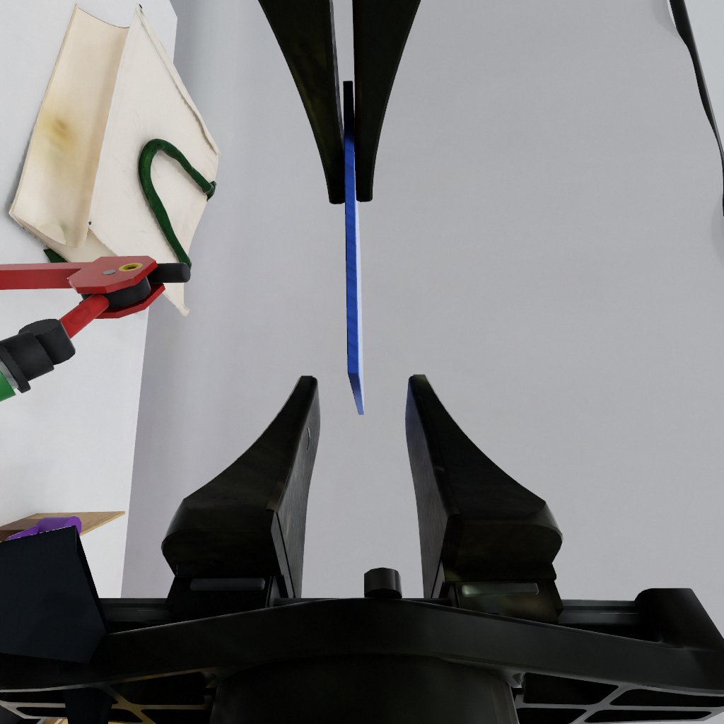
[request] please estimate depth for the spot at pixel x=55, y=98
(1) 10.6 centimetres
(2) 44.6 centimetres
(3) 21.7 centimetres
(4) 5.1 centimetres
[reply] (2) 44.6 centimetres
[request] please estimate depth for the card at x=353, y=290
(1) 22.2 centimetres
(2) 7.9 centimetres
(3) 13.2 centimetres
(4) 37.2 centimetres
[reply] (3) 13.2 centimetres
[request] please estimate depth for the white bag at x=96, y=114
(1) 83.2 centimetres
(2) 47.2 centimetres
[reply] (2) 47.2 centimetres
